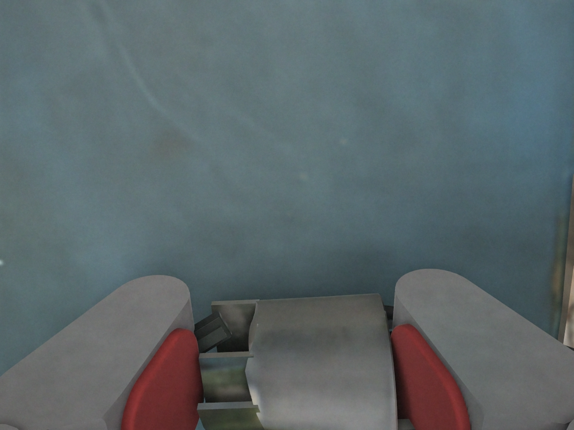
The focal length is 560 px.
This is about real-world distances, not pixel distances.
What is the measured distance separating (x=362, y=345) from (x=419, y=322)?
0.01m

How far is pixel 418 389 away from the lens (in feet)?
0.40

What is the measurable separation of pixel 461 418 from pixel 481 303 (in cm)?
3.0

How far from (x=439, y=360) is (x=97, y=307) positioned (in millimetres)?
77

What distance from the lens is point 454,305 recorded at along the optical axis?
12.6 cm

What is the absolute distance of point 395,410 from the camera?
12.5 cm

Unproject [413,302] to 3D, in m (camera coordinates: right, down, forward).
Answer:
(0.029, 0.020, 0.128)

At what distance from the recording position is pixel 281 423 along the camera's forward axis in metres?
0.13

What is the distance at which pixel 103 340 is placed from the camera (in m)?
0.12

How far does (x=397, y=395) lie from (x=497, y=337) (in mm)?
30

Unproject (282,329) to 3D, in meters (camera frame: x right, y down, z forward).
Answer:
(-0.001, 0.028, 0.134)

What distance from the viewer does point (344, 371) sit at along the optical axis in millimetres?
127

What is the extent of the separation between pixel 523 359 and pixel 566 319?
0.269 ft

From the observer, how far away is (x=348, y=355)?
128mm

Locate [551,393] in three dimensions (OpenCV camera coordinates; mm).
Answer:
(49, 33, 103)

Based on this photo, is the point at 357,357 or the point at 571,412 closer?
the point at 571,412

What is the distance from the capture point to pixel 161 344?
0.395ft

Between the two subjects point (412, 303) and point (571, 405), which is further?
point (412, 303)

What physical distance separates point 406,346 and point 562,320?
0.09 m

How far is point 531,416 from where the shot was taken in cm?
9.9

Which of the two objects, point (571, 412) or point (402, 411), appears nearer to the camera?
point (571, 412)
